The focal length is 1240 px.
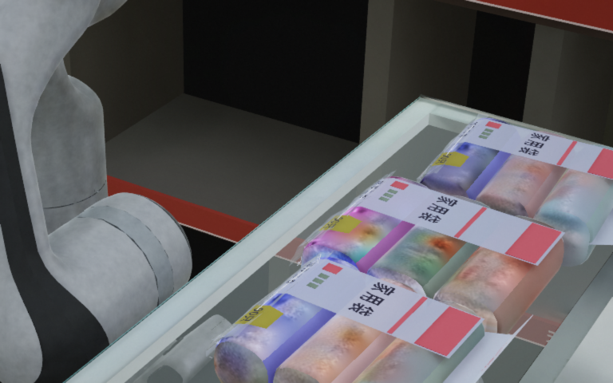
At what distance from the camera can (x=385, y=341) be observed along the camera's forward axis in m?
0.697

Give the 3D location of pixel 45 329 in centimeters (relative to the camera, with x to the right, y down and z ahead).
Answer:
(-17.0, 9.0, 80.9)

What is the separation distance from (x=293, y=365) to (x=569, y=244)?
0.239 m

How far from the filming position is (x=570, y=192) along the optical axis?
82.3cm

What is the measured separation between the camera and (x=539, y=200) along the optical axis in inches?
32.74

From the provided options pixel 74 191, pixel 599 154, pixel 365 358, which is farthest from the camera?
pixel 74 191

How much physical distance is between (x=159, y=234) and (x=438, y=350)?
29.2 centimetres

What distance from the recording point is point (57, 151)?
3.574ft

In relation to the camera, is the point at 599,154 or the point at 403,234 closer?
the point at 403,234

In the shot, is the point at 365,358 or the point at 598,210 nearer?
the point at 365,358

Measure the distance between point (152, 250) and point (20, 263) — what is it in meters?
0.112

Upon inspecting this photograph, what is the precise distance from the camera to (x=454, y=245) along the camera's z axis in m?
0.771

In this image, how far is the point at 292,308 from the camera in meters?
0.706

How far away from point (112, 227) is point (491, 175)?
270 mm

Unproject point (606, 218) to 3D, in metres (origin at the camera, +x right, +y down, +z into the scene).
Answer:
(0.201, 0.018, 0.831)

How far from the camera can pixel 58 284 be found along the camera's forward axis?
817mm

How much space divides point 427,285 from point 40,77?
0.284 meters

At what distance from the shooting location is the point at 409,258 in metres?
0.752

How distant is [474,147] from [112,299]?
27.3 cm

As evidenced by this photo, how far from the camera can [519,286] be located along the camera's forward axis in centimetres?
74.1

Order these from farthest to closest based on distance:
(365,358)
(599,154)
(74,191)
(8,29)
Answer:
(74,191), (599,154), (8,29), (365,358)

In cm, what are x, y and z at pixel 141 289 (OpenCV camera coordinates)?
(-11.6, 6.9, 87.2)

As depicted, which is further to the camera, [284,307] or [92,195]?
[92,195]
